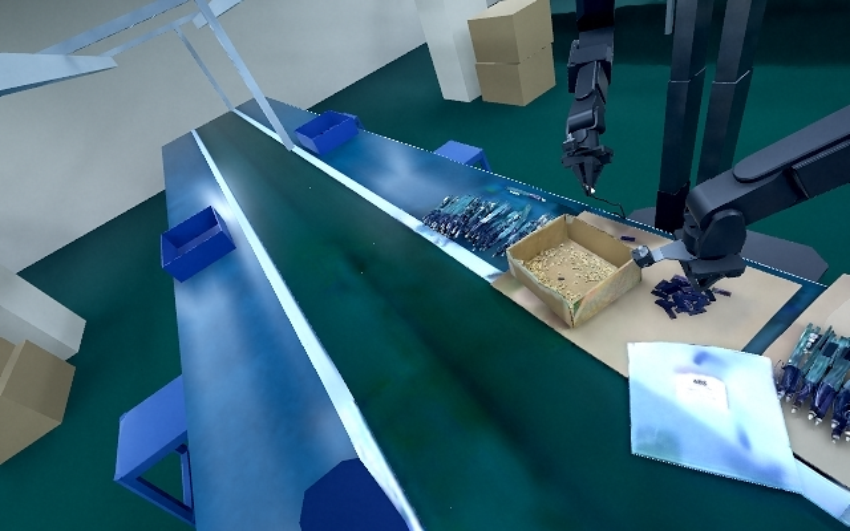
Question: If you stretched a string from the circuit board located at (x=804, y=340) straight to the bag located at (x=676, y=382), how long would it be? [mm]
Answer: 197

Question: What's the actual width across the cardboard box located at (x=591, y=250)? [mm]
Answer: 196

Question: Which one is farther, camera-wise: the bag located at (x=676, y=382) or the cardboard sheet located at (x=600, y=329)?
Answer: cardboard sheet

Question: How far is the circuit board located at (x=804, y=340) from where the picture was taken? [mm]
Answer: 559

